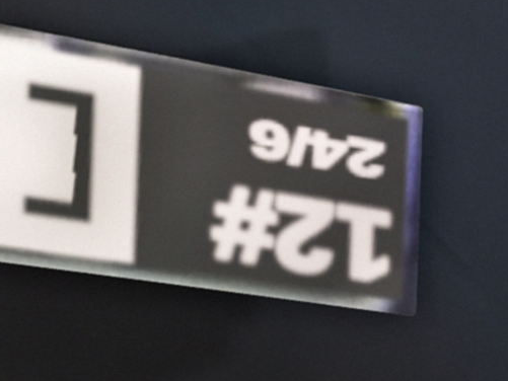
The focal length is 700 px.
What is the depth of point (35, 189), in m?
0.093
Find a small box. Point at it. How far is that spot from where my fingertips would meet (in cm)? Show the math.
Where the fingertips would meet: at (208, 198), depth ≈ 6.6 cm
Small box: at (193, 150), depth ≈ 9.1 cm
Ahead = object depth - fingertip depth = 9.1 - 6.6 = 2.5 cm
Right of the fingertips ≈ -0.1 cm
Down from the fingertips ≈ -0.4 cm
Total distance = sqrt(ahead^2 + right^2 + down^2) = sqrt(2.5^2 + (-0.1)^2 + (-0.4)^2) = 2.5 cm
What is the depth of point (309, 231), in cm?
9.1
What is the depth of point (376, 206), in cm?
9.0
